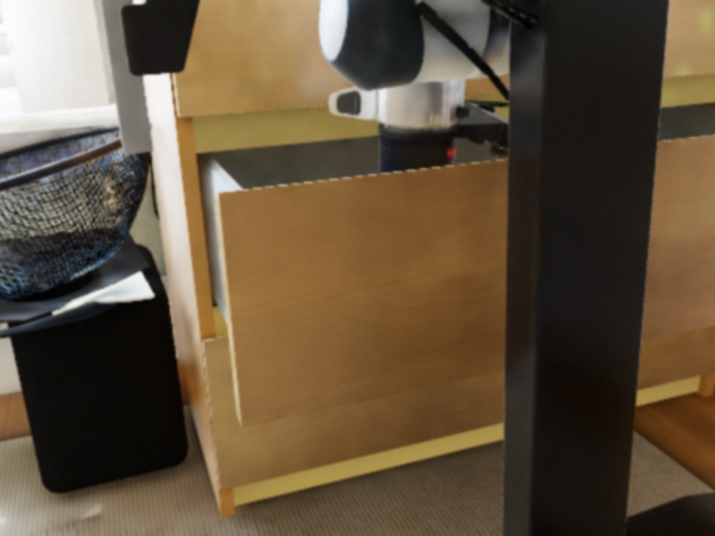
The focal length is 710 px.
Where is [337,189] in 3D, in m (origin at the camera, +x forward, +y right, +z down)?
(0.571, -0.016, -0.063)

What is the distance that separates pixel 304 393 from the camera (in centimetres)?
62.0

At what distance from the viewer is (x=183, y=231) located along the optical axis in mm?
827

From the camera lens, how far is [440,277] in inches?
24.84

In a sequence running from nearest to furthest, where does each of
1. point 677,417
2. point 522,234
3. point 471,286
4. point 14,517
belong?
point 522,234 < point 471,286 < point 14,517 < point 677,417

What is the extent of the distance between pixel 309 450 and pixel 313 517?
85mm

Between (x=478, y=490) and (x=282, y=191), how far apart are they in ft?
1.892

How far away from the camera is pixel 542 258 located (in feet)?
1.651

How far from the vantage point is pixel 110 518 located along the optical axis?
91.7cm

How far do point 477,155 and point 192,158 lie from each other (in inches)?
19.46

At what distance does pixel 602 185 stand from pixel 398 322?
8.38 inches

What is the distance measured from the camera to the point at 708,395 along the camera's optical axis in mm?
1164

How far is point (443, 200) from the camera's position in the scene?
60.8cm

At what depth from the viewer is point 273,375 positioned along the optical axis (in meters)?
0.604

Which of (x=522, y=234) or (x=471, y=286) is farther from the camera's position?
(x=471, y=286)

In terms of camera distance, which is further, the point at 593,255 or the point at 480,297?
the point at 480,297

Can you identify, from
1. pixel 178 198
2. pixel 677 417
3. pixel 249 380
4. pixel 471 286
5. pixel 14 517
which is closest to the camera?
pixel 249 380

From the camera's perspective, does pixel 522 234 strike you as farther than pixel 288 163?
No

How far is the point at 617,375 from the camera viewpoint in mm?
566

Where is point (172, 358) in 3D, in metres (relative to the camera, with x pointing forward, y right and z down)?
(0.955, -0.249, 0.121)

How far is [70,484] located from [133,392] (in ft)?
0.502

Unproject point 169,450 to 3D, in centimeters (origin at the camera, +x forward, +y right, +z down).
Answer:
(98.8, -26.2, 25.4)

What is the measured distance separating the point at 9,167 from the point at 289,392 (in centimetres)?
72.8
